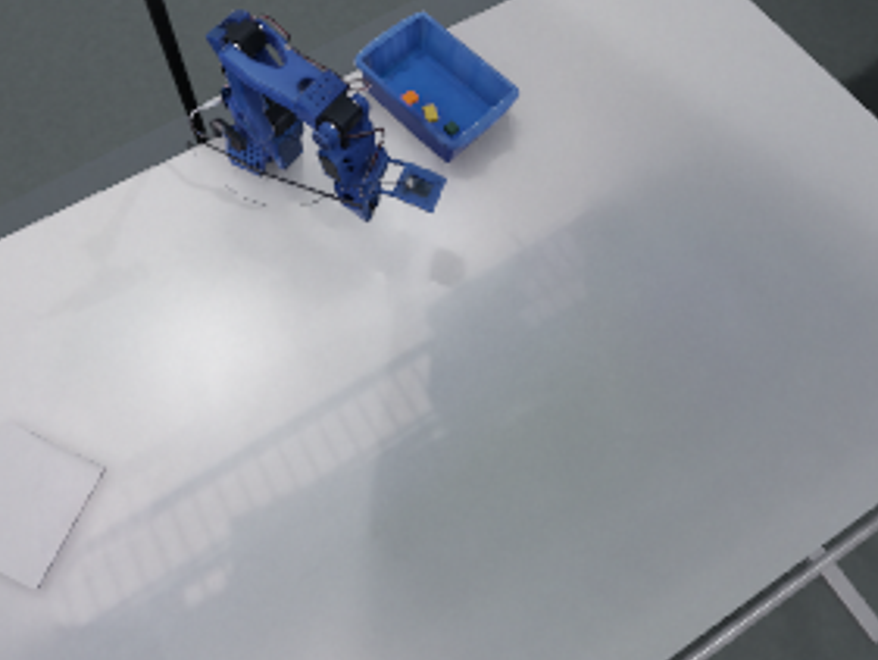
What is the width of the blue bin, in cm? Round it. 14
Checking: how far is the blue bin from my camera right now, in cm? Round it. 90
